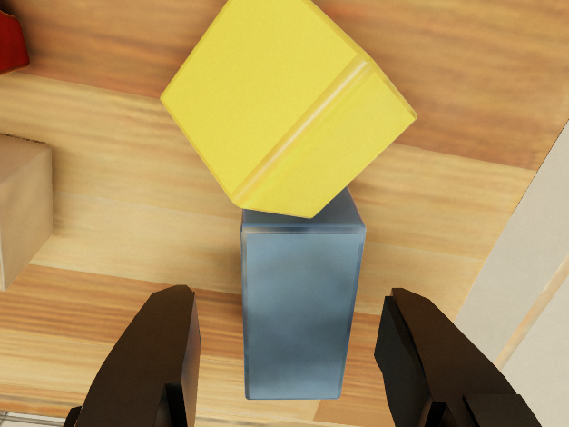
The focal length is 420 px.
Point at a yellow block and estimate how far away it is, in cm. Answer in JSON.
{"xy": [318, 121], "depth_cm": 6.1}
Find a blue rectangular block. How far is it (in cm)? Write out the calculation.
Pixel: (301, 272)
Edge pixels: (242, 292), (356, 292)
Span in the image = 356 − 242 = 114 px
Real span ≈ 2.8 cm
Depth = focal length × real span ÷ span in the image = 420 × 2.8 ÷ 114 = 10.3 cm
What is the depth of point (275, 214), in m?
0.098
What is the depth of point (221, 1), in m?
0.096
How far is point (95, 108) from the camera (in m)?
0.109
